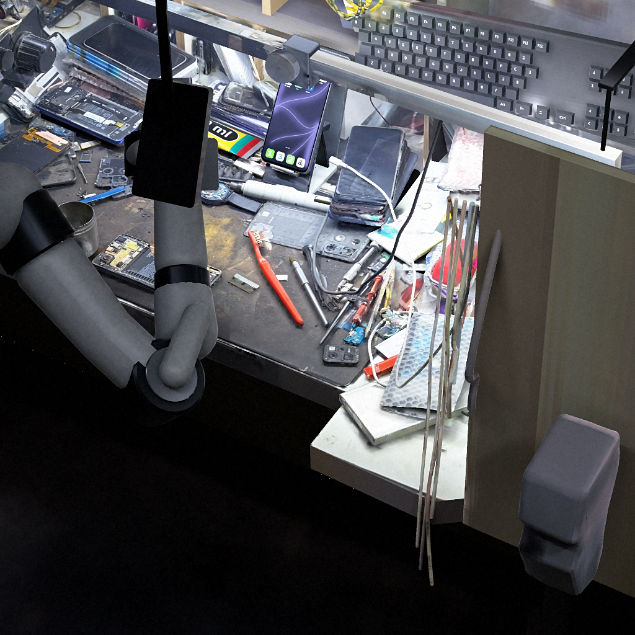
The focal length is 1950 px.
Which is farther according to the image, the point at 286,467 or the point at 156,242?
the point at 286,467

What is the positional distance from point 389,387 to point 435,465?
0.559ft

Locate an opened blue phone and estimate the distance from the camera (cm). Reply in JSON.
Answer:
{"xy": [100, 111], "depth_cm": 275.9}

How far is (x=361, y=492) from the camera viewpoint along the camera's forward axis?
3.505 metres

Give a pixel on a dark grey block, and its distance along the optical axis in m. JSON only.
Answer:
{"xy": [573, 483], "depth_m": 1.955}

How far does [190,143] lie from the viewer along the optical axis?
1.747 meters

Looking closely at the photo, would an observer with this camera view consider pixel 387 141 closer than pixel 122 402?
No

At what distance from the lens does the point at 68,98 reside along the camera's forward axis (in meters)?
2.781

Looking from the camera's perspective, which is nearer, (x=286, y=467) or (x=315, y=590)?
(x=315, y=590)

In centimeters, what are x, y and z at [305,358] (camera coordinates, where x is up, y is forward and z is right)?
(-5.0, 240.8, -1.5)

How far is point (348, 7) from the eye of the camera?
8.213 feet

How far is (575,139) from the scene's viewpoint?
220.0 centimetres

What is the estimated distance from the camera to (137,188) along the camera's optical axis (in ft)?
5.772

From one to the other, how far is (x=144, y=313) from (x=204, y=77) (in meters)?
0.498

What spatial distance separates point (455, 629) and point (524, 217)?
1.487 metres

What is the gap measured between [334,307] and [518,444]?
0.428 m

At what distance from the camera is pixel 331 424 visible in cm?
232.4

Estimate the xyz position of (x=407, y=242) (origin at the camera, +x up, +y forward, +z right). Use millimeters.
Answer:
(98, 2548, 118)

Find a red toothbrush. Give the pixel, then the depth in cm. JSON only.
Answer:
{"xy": [289, 304], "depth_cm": 246.7}

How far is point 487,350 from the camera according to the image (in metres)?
2.059
